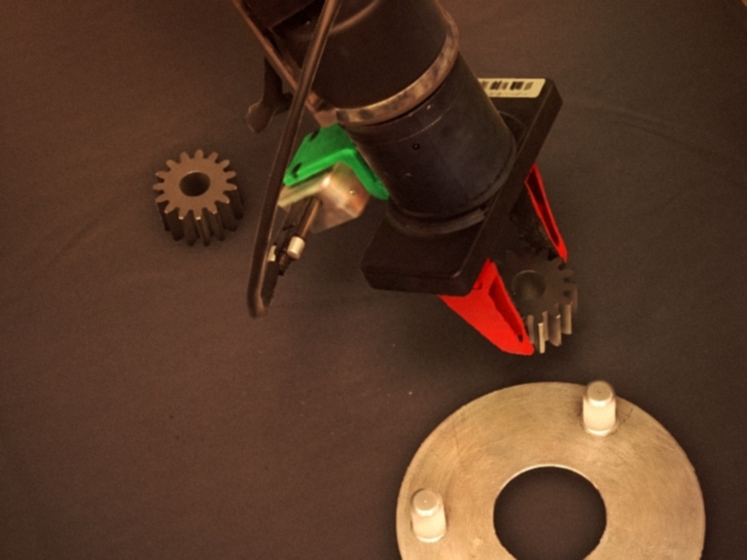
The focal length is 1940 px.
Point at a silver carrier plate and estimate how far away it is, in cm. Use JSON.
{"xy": [622, 451], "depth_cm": 87.8}
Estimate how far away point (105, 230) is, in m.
0.981
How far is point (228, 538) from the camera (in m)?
0.882
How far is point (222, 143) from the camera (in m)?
1.004
